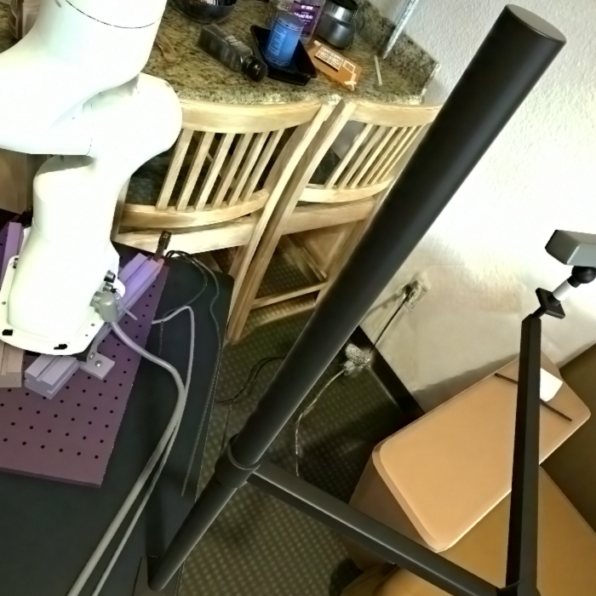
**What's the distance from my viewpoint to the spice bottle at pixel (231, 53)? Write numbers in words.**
One thousand two hundred ten millimetres.

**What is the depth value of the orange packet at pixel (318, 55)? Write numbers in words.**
One thousand four hundred sixteen millimetres.

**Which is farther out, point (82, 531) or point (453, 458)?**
Point (453, 458).

